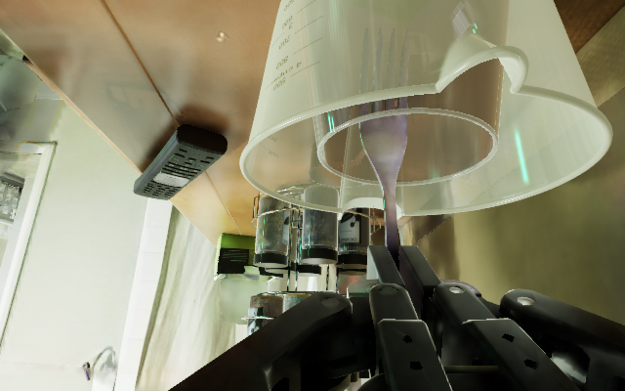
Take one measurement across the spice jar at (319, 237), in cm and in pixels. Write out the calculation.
True size ~ 4.3 cm
Opposite edges: (302, 237), (337, 237)
Size in pixels = 337 - 302 = 35 px
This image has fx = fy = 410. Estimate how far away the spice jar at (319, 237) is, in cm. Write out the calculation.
Distance from the camera = focal length * true size / size in pixels = 410 * 4.3 / 35 = 50.4 cm
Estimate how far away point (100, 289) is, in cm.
163.1
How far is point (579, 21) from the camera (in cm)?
24.6
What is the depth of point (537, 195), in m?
0.320
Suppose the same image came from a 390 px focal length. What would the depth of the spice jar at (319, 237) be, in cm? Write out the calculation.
Distance from the camera = focal length * true size / size in pixels = 390 * 4.3 / 35 = 47.9 cm
